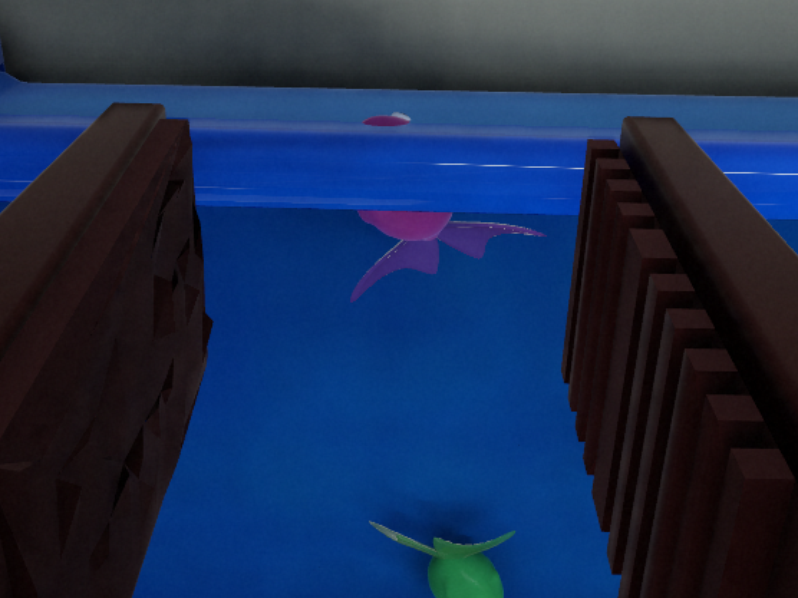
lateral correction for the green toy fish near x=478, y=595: right
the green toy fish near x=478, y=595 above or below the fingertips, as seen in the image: below
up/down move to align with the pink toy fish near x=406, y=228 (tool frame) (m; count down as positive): 0.04
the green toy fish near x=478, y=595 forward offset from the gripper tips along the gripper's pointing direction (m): 0.10
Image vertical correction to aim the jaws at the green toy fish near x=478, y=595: down
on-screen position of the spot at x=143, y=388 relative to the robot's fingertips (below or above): below
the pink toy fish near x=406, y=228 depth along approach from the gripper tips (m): 0.09
